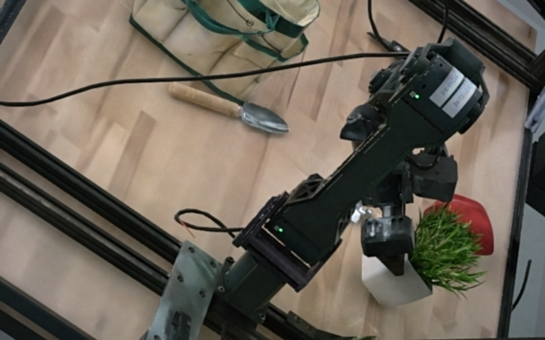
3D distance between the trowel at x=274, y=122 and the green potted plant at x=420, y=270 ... 0.3 m
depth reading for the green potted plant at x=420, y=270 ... 2.4 m
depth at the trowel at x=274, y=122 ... 2.5 m
